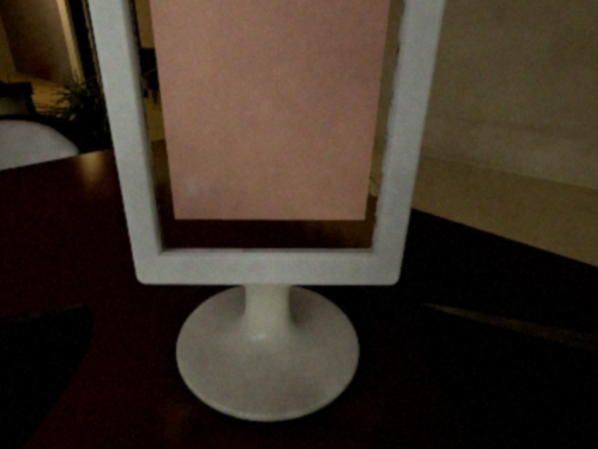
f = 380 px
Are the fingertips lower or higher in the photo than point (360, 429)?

higher

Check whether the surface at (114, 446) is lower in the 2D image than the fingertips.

yes

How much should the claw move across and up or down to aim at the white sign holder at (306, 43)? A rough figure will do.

2 centimetres right, 9 centimetres up

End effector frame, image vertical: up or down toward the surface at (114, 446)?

down

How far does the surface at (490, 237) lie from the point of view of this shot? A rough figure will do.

around 29 centimetres

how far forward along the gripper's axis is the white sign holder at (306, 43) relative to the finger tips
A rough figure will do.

around 4 centimetres

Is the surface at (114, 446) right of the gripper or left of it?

left

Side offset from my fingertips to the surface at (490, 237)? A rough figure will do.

17 centimetres right

